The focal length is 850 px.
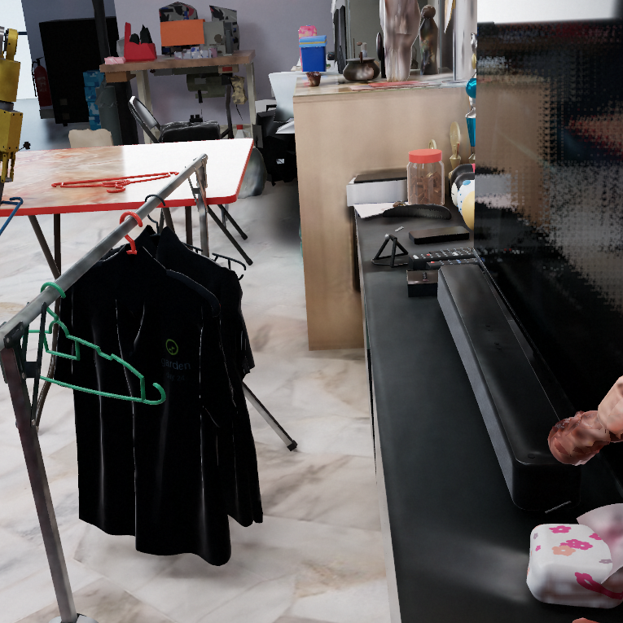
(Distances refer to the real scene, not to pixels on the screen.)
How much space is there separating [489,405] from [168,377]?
0.71m

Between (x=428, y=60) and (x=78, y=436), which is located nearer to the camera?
(x=78, y=436)

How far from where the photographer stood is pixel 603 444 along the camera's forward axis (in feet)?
2.68

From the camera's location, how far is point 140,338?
169.6 centimetres

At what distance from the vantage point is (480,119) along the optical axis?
6.060 feet

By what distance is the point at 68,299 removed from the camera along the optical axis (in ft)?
5.86

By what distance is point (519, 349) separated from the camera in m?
1.44

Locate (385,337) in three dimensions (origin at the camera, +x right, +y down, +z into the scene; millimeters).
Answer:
(151, 53, 1728)

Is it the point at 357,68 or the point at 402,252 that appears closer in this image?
the point at 402,252

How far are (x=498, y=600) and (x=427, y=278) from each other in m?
1.04

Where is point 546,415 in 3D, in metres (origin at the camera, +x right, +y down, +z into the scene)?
(0.339, 0.151, 1.228)

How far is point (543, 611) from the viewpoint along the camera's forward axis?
0.97m

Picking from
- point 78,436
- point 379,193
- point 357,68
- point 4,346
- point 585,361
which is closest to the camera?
point 4,346

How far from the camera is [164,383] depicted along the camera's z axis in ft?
5.73

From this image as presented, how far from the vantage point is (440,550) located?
108.7 centimetres

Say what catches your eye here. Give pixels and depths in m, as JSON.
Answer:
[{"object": "black stand", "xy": [388, 235], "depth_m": 2.144}, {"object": "jar", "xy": [426, 169], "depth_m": 2.569}, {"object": "black soundbar", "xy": [529, 419], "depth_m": 1.217}, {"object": "metal clothes rack", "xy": [45, 510], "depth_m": 1.215}, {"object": "white floral box", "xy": [563, 568], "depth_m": 0.957}]

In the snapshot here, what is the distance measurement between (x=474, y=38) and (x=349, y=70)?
0.51 m

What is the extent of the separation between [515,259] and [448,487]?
548 millimetres
